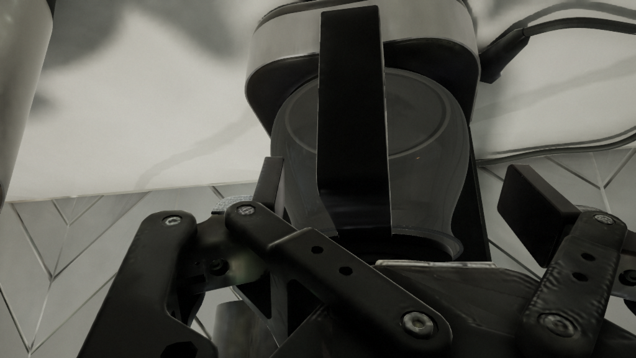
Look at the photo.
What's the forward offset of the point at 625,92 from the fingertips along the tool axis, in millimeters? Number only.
151
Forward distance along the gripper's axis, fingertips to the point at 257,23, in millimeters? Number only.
121
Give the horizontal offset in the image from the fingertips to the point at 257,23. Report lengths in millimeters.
left 66
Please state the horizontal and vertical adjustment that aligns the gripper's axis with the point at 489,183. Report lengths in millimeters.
right 146, then down 115
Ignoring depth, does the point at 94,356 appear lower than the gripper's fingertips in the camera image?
yes
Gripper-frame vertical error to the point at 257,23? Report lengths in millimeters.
up 44
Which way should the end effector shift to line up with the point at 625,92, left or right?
right
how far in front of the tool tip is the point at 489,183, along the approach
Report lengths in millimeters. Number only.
200
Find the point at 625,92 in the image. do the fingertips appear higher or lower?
lower
